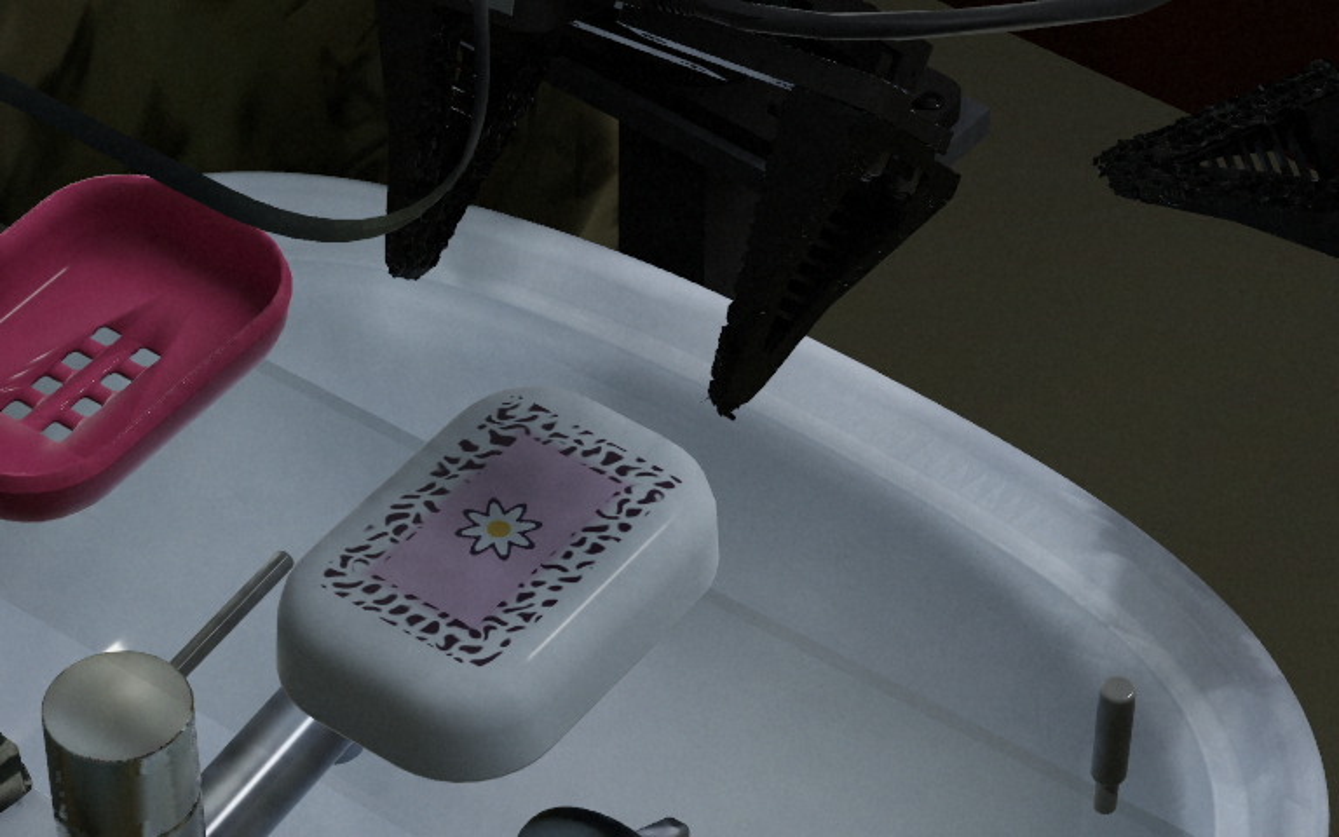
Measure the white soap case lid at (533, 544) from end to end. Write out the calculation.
True size: about 11.6 cm
Edge pixels: (343, 735), (650, 428)
Apparent size = sqrt((650 - 343)^2 + (735 - 428)^2) = 434 px
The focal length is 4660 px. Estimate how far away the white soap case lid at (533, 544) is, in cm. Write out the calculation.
Depth = focal length * true size / apparent size = 4660 * 11.6 / 434 = 124.6 cm
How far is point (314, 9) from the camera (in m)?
1.829
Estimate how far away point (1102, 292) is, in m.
2.814
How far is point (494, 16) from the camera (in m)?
1.052
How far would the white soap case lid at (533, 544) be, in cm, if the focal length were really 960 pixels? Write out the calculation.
Depth = focal length * true size / apparent size = 960 * 11.6 / 434 = 25.7 cm
